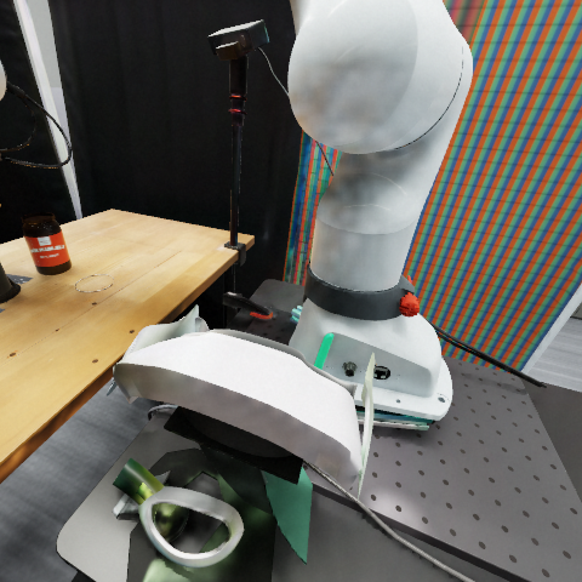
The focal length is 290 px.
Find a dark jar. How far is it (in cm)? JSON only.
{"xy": [49, 258], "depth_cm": 64.7}
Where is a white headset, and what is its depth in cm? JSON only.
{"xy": [260, 398], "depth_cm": 16.1}
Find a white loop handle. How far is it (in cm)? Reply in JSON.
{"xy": [153, 507], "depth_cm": 28.4}
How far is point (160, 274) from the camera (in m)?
0.707
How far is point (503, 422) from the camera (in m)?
0.406
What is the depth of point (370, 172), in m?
0.319
